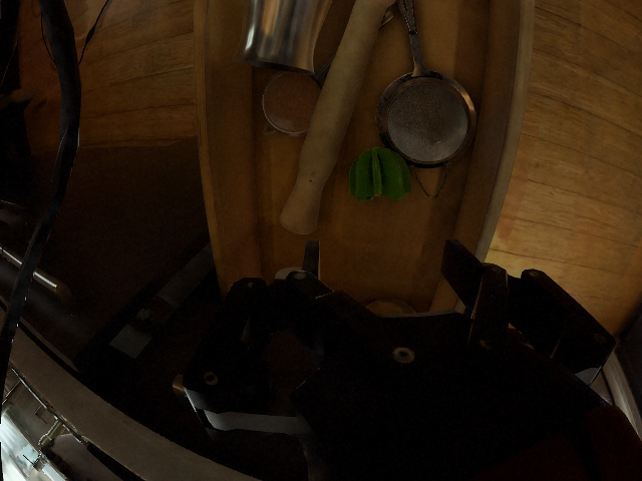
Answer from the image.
Input: Which is the more distant of the wooden rolling pin at pixel 307,208 and the surface at 612,332?
Options: the surface at 612,332 | the wooden rolling pin at pixel 307,208
Output: the surface at 612,332
Input: Depth estimate for the mesh strainer at pixel 423,134, please.
Options: 41.4 cm | 21.7 cm | 79.0 cm
Output: 21.7 cm
Input: Tell me how much more distant the surface at 215,83 is than the surface at 522,397.
Options: 4.5 cm | 19.5 cm | 7.3 cm | 12.0 cm
Output: 19.5 cm
Input: Say how far the surface at 522,397 is from the mesh strainer at pixel 423,134.
Options: 10.3 cm | 21.7 cm
Output: 21.7 cm
Input: How much farther from the viewer is the surface at 219,46 than the surface at 425,475?
Options: 28.2 cm | 12.5 cm | 18.8 cm
Output: 18.8 cm
Input: If I'm looking through this camera, how far away is the surface at 399,278?
Options: 76.8 cm | 36.7 cm | 8.4 cm | 17.5 cm
Output: 36.7 cm
